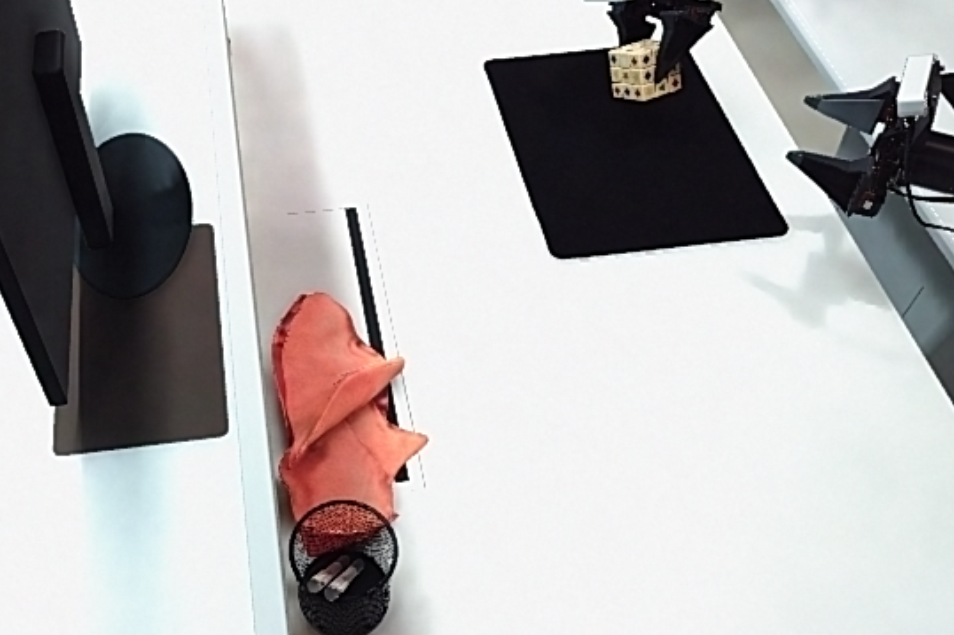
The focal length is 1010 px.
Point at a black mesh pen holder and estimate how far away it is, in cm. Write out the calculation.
Location: (346, 625)
Opposite edges: (292, 570), (393, 570)
Size in the image = 393 - 292 = 101 px
Physical size: about 8.2 cm
Distance from the camera = focal length * physical size / size in the image = 1010 * 8.2 / 101 = 82.0 cm
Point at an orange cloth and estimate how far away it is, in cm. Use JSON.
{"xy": [344, 439], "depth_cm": 100.2}
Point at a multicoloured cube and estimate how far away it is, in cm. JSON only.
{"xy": [635, 62], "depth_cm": 119.4}
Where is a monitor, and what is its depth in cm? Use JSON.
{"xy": [20, 204], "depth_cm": 86.8}
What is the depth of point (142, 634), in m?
0.896
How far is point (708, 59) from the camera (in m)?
1.376
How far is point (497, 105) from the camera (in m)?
1.319
